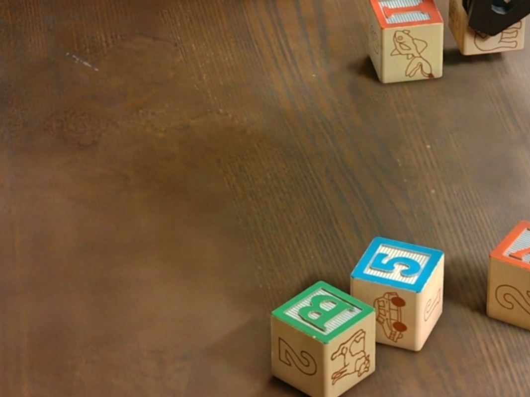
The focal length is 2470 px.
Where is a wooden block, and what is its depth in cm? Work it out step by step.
Pixel: (409, 315)
Edge pixels: (385, 343), (407, 243)
Size in the image = sqrt((407 - 385)^2 + (343 - 243)^2) = 102 px
Actual size: about 4.1 cm
Depth = focal length * actual size / size in the image = 2470 * 4.1 / 102 = 99.3 cm
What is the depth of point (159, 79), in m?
1.152
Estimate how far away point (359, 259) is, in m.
1.032
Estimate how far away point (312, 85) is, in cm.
114.7
